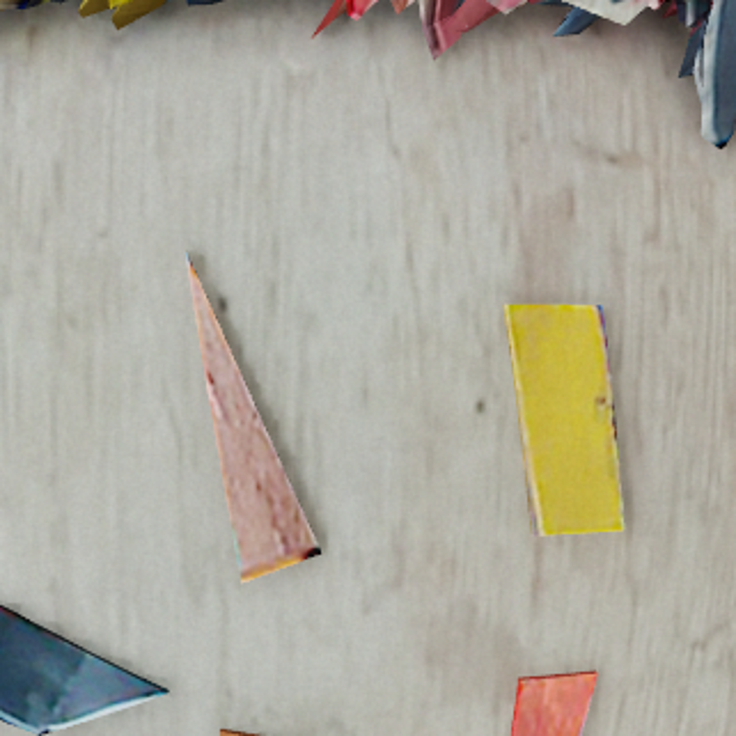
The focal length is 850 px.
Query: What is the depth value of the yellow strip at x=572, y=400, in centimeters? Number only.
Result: 18.6
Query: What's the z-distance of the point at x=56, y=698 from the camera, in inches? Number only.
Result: 7.0
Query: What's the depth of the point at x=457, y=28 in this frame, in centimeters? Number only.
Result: 17.9
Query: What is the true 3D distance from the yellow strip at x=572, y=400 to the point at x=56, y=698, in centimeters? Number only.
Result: 13.6
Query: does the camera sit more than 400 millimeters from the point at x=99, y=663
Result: no
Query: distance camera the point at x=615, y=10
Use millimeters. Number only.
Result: 168
